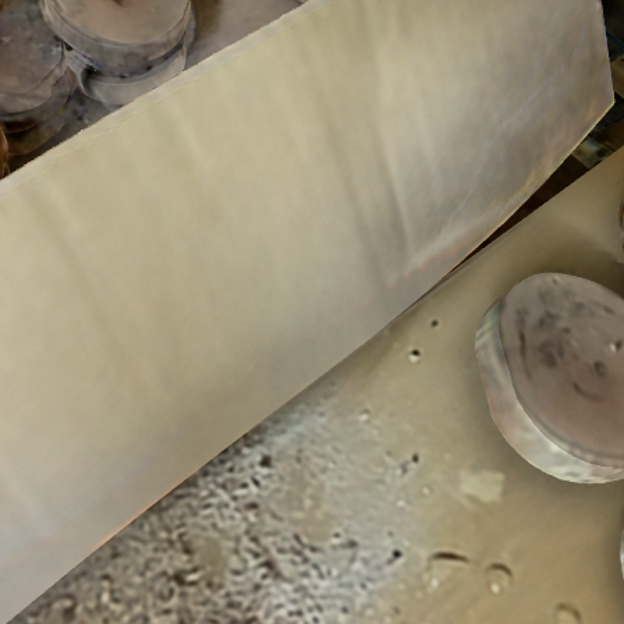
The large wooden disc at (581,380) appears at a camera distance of 8.6 in.
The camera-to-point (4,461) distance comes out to 6.9 in.
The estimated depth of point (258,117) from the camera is 7.6 in.
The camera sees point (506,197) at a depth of 10.0 in.
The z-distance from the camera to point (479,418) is 9.1 in.
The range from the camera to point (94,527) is 7.4 in.
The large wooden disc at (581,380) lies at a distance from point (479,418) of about 1.3 in.
